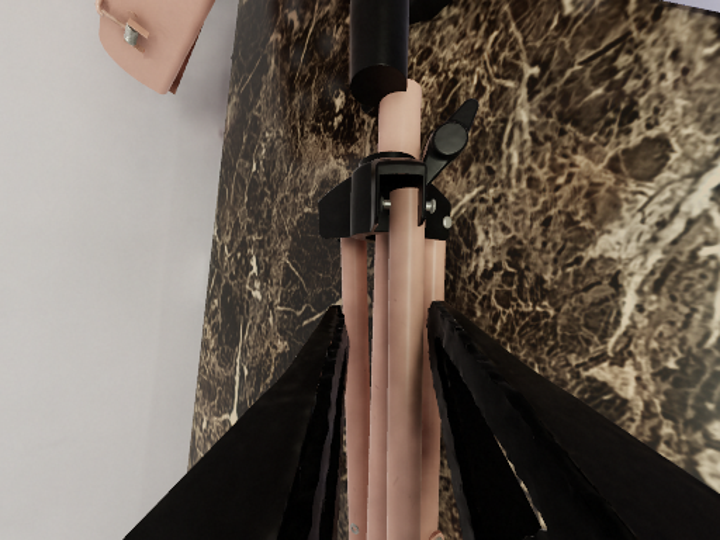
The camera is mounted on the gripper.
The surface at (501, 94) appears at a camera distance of 12.5 cm.
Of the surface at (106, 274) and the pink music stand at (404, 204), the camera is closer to the pink music stand at (404, 204).
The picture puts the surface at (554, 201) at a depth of 11.2 cm.
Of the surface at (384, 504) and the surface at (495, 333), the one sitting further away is the surface at (495, 333).
